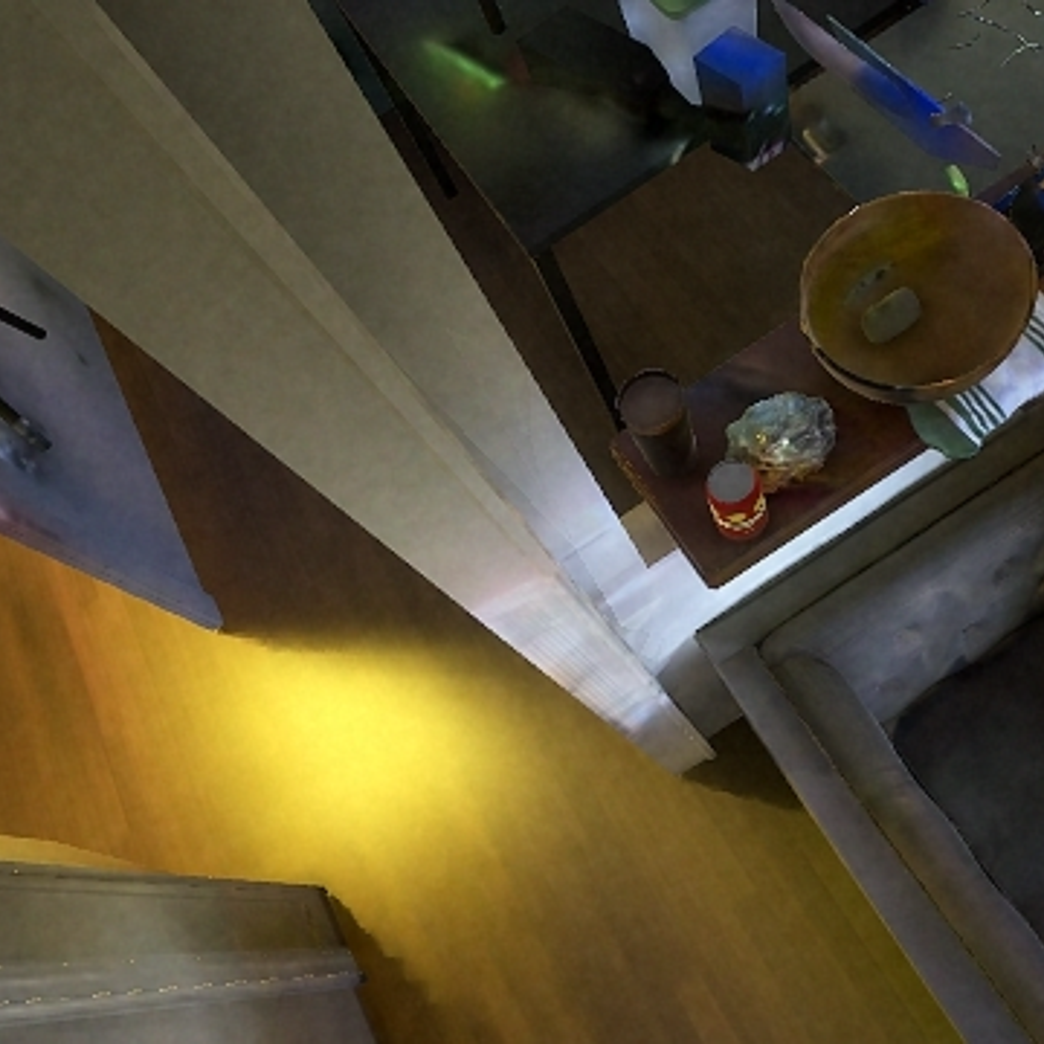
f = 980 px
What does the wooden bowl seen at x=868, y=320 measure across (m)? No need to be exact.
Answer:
0.3 m
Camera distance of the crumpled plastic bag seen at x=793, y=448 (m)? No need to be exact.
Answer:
1.2 m
